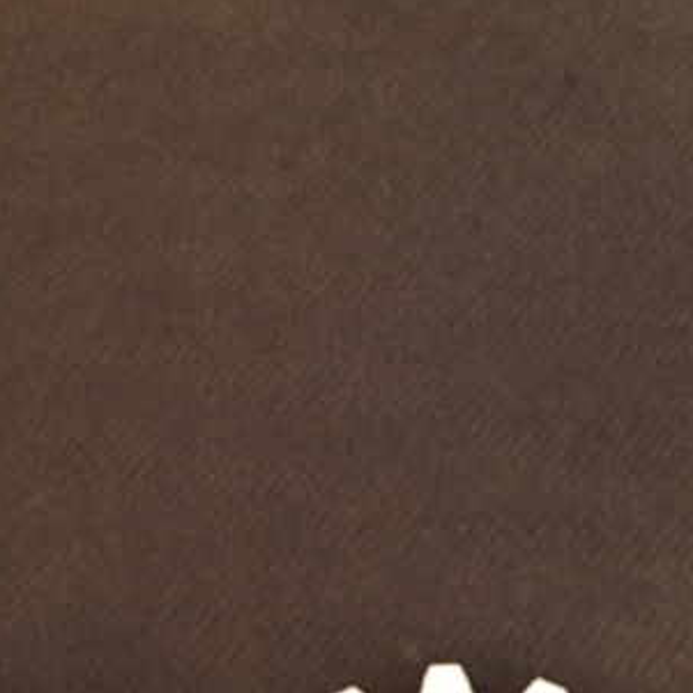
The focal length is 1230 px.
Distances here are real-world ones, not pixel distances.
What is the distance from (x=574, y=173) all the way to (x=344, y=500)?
48 mm

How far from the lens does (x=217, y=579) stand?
12.9cm

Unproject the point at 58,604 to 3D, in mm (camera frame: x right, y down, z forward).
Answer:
(-29, 26, 128)

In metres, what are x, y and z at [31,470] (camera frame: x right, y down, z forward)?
(-0.034, 0.013, 0.133)

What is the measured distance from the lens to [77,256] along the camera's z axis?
0.463ft

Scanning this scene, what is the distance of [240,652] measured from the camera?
0.13m

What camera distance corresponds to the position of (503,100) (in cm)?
14.8

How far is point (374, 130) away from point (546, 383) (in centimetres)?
3.7

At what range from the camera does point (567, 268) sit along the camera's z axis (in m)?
0.14

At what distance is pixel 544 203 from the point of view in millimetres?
144

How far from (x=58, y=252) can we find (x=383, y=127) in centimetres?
4.1

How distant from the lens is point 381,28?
152 millimetres

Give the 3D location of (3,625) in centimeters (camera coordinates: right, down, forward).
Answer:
(-3.5, 2.8, 12.7)

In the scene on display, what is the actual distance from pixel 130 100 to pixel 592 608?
79 mm

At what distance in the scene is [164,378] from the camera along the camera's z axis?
5.36 inches

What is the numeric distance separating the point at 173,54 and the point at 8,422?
5.0cm

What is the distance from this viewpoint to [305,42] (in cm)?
15.1
